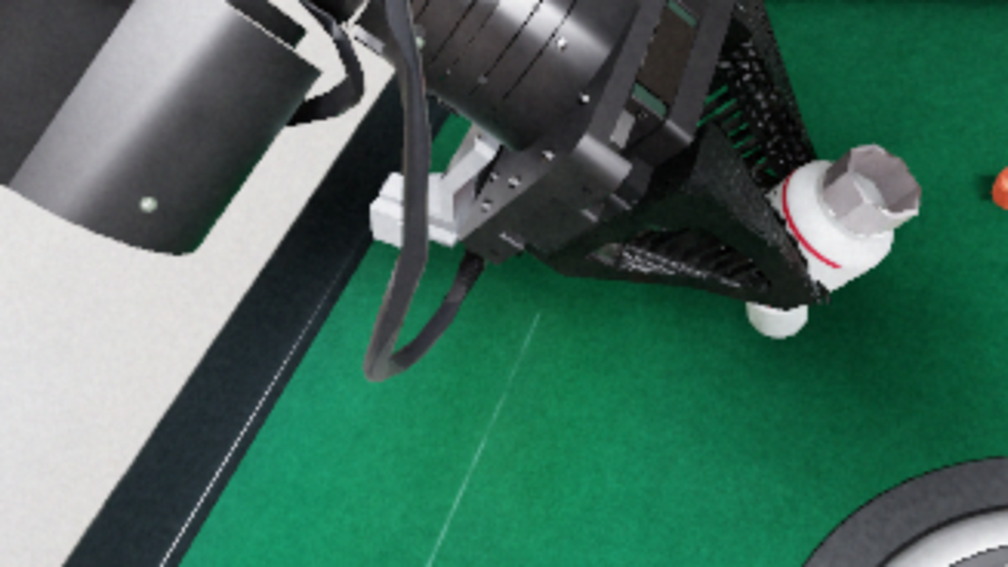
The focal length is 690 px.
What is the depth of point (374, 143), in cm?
48.5
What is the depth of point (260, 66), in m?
0.159
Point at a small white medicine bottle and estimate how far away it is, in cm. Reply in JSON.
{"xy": [815, 208], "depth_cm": 19.7}
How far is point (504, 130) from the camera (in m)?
0.184
